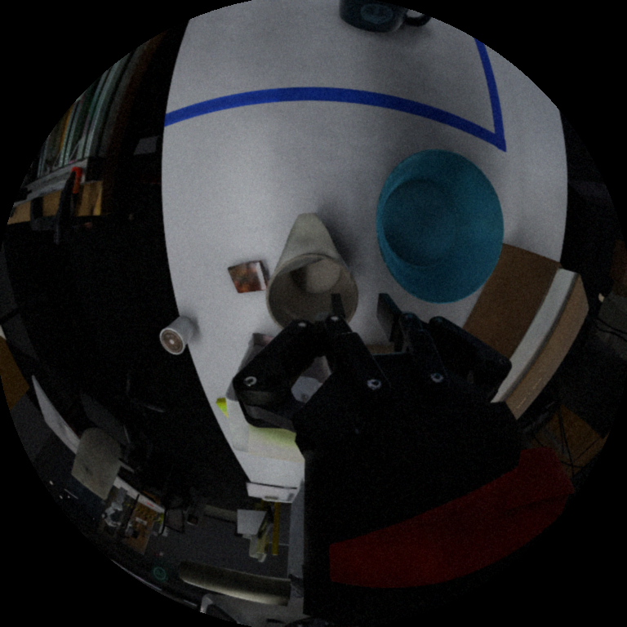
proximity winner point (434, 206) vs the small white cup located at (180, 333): point (434, 206)
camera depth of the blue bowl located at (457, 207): 23.2 centimeters
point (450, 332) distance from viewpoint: 10.8 centimeters
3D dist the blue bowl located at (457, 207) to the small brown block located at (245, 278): 30.6 centimeters
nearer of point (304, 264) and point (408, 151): point (304, 264)
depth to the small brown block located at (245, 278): 27.5 centimeters
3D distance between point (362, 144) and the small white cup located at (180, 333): 35.5 centimeters
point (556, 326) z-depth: 14.5 centimeters
